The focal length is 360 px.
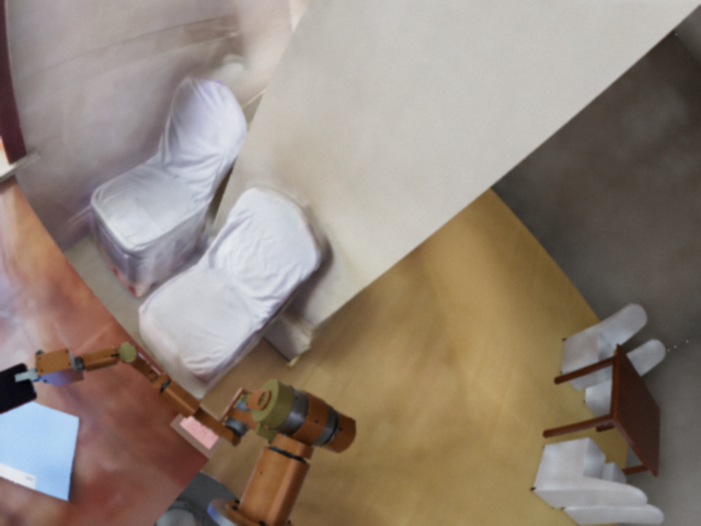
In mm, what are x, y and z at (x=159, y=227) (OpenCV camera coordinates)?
(-810, -151, 1390)

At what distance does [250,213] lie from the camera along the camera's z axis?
128.4 centimetres

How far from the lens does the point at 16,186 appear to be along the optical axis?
0.871 metres

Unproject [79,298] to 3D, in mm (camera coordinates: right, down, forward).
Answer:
(-809, 106, 873)

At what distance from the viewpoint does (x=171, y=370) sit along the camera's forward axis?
4.938 ft

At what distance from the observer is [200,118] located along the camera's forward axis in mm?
1345

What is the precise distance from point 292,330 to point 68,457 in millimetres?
1159

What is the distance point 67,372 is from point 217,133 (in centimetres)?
107.1

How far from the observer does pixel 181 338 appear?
1298 millimetres

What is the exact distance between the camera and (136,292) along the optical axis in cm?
160.5

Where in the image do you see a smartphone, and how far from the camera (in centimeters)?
(9,398), 51.0 centimeters

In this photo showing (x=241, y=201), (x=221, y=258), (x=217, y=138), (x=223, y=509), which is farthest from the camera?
(x=221, y=258)

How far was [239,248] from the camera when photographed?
4.561ft

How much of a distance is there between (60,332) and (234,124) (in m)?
0.965

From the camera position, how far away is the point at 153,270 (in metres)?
1.586

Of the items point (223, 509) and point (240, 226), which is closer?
point (223, 509)

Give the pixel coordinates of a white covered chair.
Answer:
(267, 260)

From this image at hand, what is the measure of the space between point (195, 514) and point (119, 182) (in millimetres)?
1424

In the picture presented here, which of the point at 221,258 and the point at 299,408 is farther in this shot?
the point at 221,258
